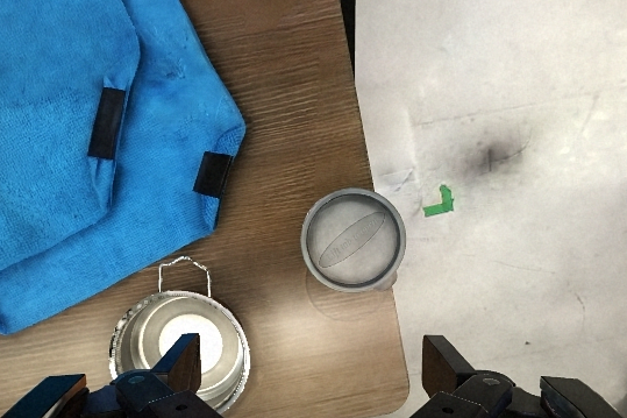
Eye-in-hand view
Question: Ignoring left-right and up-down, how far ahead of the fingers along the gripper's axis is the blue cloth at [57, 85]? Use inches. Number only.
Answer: 5.6

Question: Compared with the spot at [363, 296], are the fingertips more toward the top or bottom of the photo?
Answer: Bottom

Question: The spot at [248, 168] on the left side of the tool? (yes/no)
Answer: Yes

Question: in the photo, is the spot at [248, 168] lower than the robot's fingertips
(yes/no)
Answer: No

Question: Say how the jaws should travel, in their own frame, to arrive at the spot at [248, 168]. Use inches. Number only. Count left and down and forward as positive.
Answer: (1.7, -3.2, 5.8)

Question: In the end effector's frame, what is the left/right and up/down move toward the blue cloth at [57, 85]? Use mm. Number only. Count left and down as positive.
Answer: (177, -138)

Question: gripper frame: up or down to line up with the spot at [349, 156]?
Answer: up

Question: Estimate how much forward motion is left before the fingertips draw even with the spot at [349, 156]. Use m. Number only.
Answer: 0.148

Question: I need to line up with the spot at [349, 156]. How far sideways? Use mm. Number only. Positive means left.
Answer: -31

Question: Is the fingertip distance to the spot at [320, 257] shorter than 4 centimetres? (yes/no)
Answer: No

